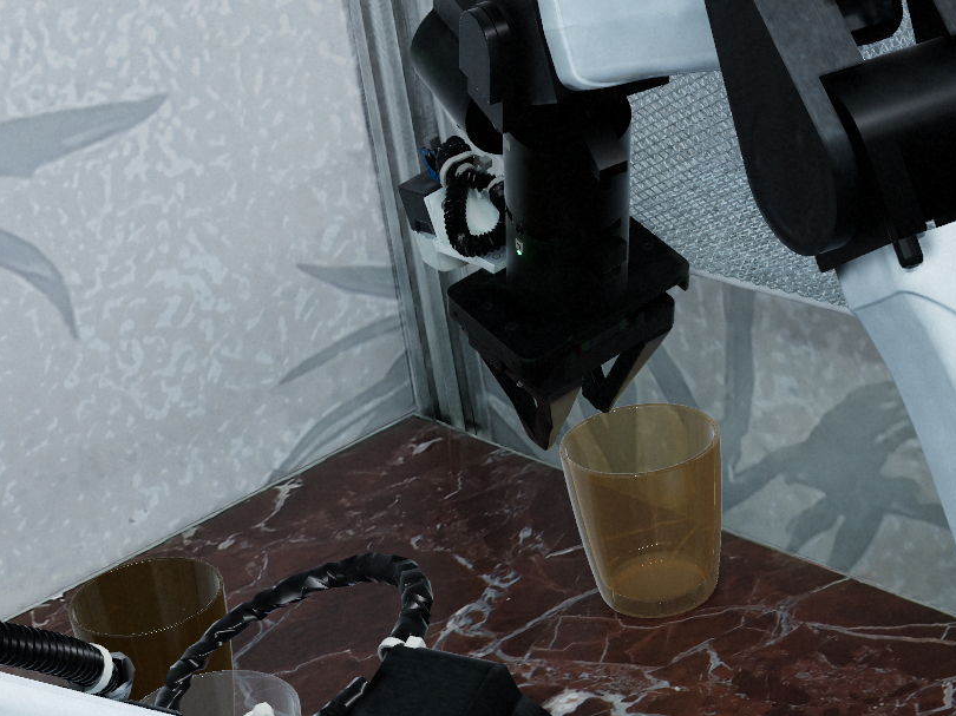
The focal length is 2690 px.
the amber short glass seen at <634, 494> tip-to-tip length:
0.11 m
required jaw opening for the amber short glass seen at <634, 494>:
0.08 m
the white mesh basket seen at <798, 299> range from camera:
1.27 m
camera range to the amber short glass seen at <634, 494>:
1.36 m
